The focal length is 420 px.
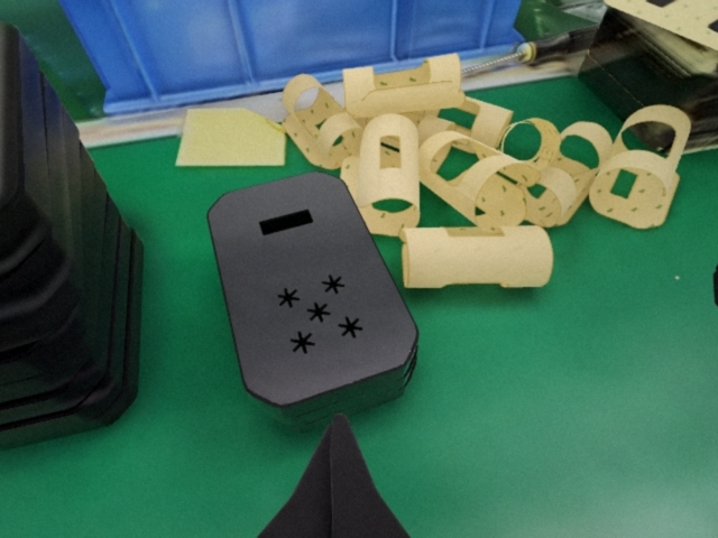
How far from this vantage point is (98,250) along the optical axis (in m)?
0.223

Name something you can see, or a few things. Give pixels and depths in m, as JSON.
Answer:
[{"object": "black handled screwdriver", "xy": [580, 44], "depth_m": 0.456}, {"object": "black case", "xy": [309, 261], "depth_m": 0.236}]

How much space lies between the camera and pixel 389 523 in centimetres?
6.2

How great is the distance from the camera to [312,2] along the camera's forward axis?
0.385 meters

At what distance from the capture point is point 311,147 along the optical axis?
37.4cm

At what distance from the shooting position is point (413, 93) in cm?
32.8

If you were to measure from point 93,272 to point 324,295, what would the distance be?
12.1cm

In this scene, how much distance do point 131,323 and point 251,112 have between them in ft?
0.786

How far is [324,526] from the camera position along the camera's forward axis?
0.065 meters

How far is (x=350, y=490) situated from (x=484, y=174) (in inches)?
8.88

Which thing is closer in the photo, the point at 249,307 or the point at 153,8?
the point at 249,307

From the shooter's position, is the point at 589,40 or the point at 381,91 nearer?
the point at 381,91

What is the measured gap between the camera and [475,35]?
461mm

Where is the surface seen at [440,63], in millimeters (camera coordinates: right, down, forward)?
(63, -159, 326)

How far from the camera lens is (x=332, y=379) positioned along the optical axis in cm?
19.8

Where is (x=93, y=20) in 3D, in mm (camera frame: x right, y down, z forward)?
(-224, -210, 343)

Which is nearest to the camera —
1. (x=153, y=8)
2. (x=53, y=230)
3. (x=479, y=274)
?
(x=53, y=230)

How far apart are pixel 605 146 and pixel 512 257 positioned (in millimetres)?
146
